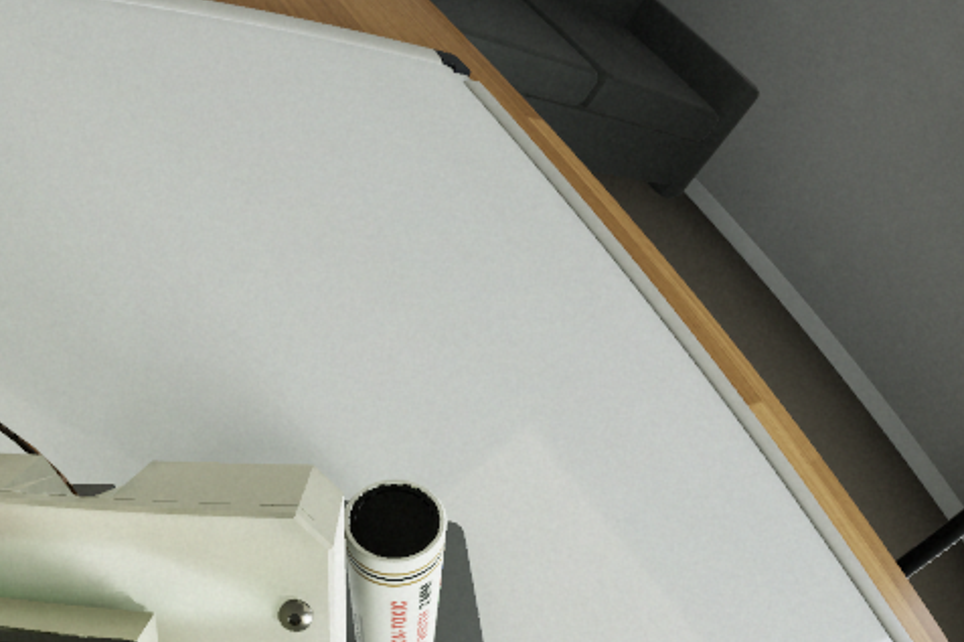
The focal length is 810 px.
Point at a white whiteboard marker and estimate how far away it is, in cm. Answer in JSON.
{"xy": [406, 576], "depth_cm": 12.8}
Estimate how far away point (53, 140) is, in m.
0.354
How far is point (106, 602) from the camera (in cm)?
9.0
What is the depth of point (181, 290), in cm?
32.7
